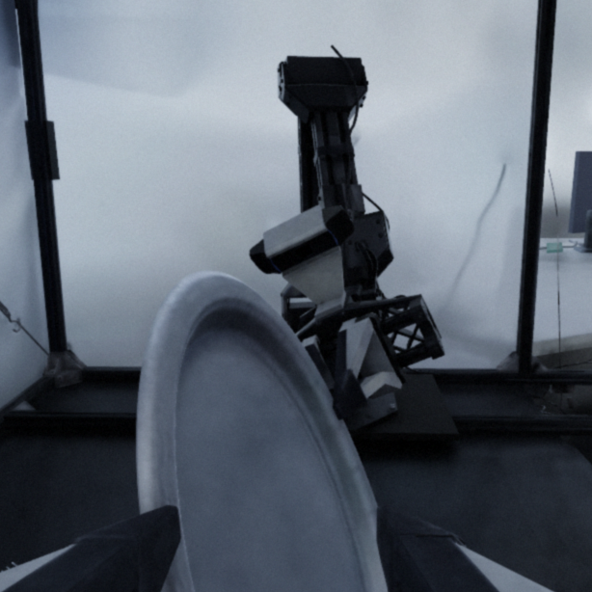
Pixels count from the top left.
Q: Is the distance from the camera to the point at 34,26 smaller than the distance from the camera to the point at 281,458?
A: No
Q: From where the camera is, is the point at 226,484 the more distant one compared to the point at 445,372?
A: No
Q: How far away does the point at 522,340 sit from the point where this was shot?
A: Approximately 908 mm
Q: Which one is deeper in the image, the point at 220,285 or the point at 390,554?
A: The point at 220,285
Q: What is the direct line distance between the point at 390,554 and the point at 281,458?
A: Approximately 187 mm
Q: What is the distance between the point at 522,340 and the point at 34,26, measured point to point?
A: Approximately 857 mm
